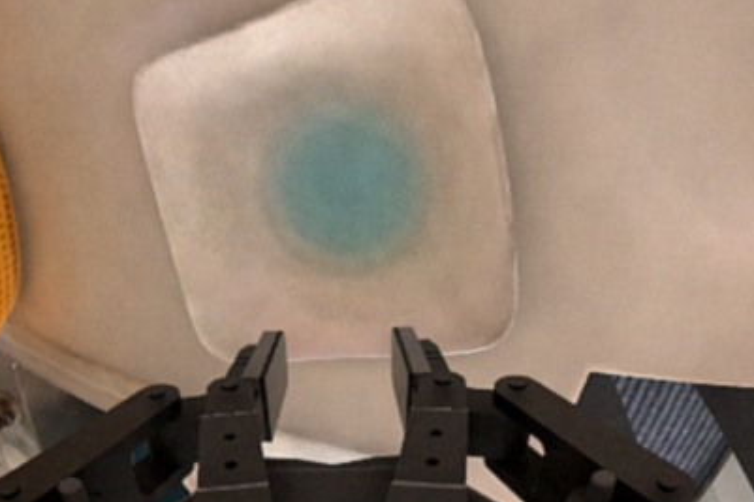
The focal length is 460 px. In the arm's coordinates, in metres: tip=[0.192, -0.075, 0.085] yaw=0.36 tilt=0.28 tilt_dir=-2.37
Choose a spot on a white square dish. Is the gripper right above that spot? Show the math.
White square dish: at (393, 175)
Where the gripper would land: (379, 277)
Error right in the image ≈ 0.008 m
Error up in the image ≈ 0.048 m
Image right, in the arm's axes = (cos(yaw), sin(yaw)) = (cos(0.36), sin(0.36)) = (0.936, 0.352)
Image up, in the arm's axes = (-sin(yaw), cos(yaw)) = (-0.352, 0.936)
Move = error right × image right + error up × image up = 0.008 × (0.936, 0.352) + 0.048 × (-0.352, 0.936) = (-0.009, 0.048) m
Target = tip + move = (0.192, -0.075) + (-0.009, 0.048) = (0.183, -0.027) m
Distance to move = √((-0.009)² + 0.048²) = 0.049 m
Lined up (within 0.02 m)? 0.049 ≥ 0.02, so no
